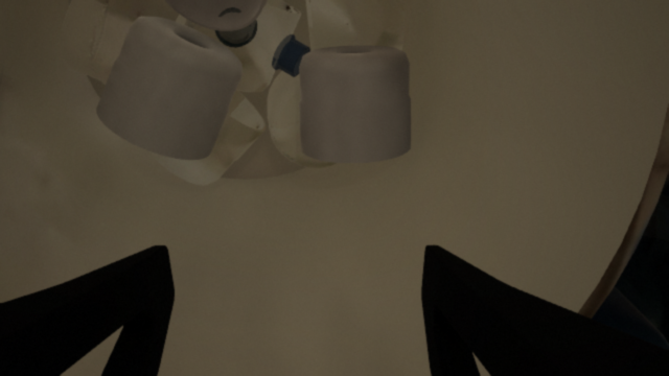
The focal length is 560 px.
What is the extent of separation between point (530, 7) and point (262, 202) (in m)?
0.214

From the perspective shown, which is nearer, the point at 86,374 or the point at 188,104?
the point at 86,374

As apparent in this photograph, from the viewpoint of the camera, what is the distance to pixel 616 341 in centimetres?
6.5

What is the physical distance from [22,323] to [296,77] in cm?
27.1

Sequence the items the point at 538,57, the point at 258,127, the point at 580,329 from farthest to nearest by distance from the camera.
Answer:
the point at 258,127 → the point at 538,57 → the point at 580,329

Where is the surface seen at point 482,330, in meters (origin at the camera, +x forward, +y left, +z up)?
(0.081, -0.022, -0.021)

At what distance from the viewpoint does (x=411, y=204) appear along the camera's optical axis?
10.54 inches

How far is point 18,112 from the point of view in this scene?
0.264 m

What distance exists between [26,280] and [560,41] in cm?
20.9

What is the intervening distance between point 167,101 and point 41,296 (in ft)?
0.611

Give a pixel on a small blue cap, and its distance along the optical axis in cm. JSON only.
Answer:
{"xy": [290, 48], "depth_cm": 31.4}

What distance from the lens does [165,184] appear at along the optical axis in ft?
1.146

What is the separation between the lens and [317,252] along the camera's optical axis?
0.288 meters

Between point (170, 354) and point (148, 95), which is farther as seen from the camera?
point (148, 95)

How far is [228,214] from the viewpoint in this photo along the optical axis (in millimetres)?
340

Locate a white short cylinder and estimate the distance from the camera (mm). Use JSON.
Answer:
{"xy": [160, 84], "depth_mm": 255}

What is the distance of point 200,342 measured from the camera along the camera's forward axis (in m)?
0.231

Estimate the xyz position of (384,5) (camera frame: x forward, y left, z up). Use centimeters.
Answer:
(29.9, -2.7, 9.8)

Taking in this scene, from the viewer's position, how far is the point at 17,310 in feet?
0.251
